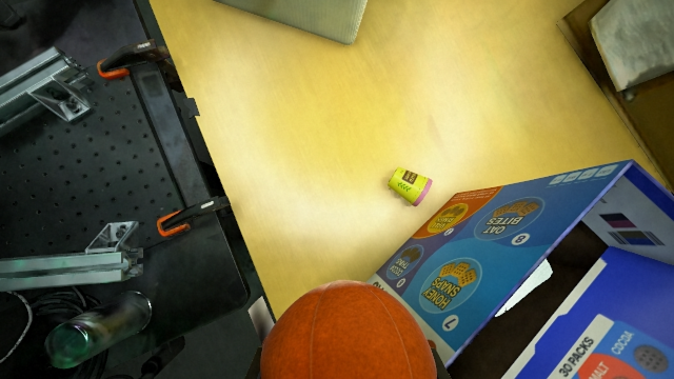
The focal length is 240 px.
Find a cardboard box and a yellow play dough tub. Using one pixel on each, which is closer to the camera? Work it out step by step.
Cardboard box: pixel (653, 132), depth ~ 42.0 cm
Yellow play dough tub: pixel (411, 188), depth ~ 36.4 cm
Depths: 36.4 < 42.0
Closer: yellow play dough tub
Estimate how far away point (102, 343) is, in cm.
28.5
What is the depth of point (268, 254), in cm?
38.2
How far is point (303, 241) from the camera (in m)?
0.388
